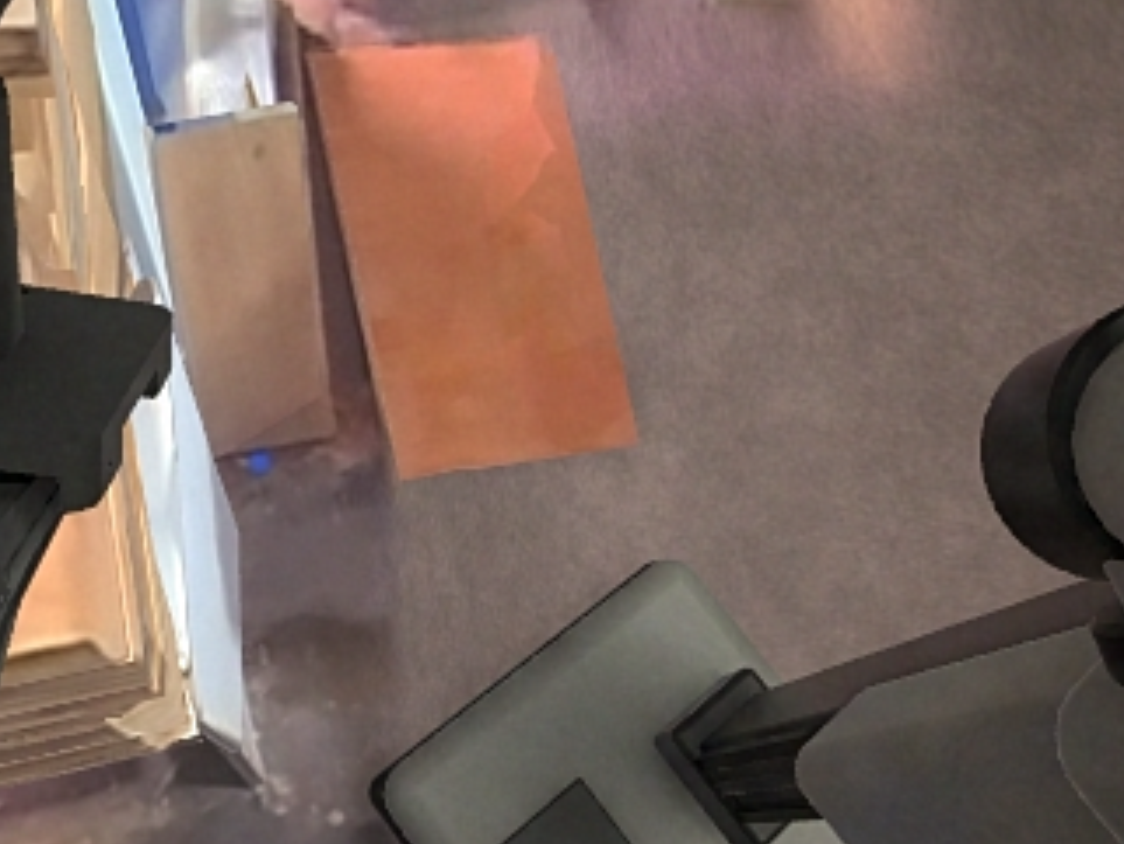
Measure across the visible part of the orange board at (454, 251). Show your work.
Real size ≈ 38.9 cm
Endpoints: (354, 273), (591, 222)
Size in the image = sqrt((591 - 354)^2 + (273 - 222)^2) = 242 px
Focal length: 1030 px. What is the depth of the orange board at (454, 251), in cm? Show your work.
Distance from the camera = focal length * real size / size in the image = 1030 * 38.9 / 242 = 165.6 cm
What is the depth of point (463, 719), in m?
1.188
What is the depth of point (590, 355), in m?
1.572
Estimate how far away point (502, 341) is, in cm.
154.8
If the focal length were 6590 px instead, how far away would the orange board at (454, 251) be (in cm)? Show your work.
Distance from the camera = focal length * real size / size in the image = 6590 * 38.9 / 242 = 1059.3 cm
